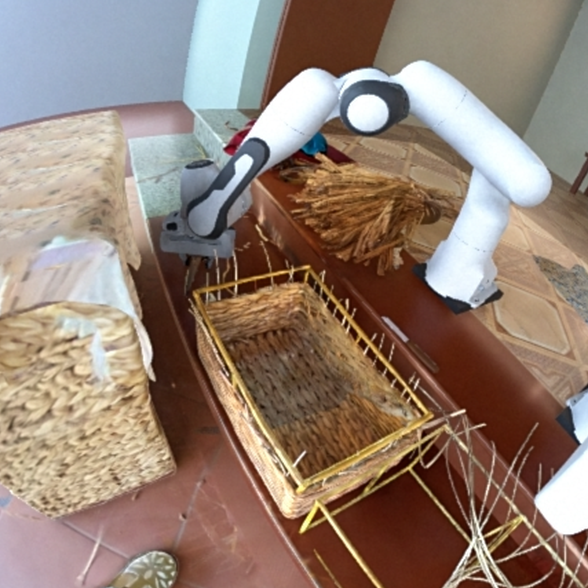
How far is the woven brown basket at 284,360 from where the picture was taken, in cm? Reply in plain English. The distance from the camera to the woven brown basket at 284,360 is 79.0 centimeters.
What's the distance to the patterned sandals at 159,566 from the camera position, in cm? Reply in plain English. The z-distance from the camera to the patterned sandals at 159,566 is 51.4 centimeters.
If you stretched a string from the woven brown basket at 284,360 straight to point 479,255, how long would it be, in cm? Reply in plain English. A straight line from the woven brown basket at 284,360 to point 479,255 would be 49.1 centimeters long.
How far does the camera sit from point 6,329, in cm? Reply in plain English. The camera is separated from point 6,329 by 31.3 centimeters.
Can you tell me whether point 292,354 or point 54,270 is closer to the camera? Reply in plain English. For point 292,354 versus point 54,270, closer to the camera is point 54,270.
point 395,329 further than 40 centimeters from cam yes
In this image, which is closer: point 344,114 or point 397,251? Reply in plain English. Measured from the camera, the closer of point 344,114 and point 397,251 is point 344,114.
